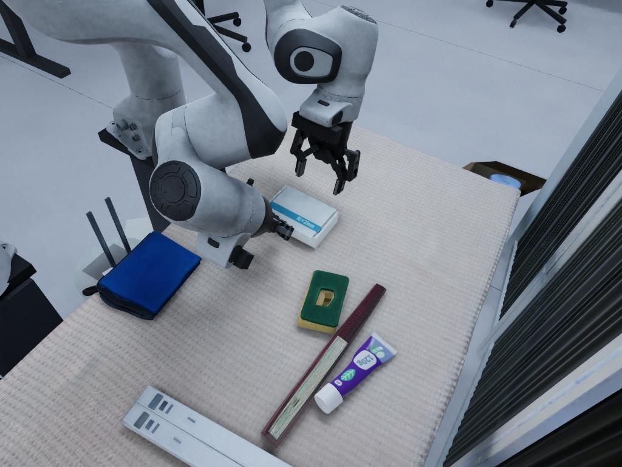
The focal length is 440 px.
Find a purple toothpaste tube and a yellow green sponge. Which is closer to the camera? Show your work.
Purple toothpaste tube: pixel (363, 367), depth ≈ 69.9 cm
Yellow green sponge: pixel (322, 286), depth ≈ 78.4 cm
Comparison: 69.9 < 78.4
Answer: purple toothpaste tube
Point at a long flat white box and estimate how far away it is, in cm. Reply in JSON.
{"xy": [177, 436], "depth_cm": 61.6}
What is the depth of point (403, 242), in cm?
90.6
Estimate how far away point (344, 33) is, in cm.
70.3
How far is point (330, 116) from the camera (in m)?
0.743
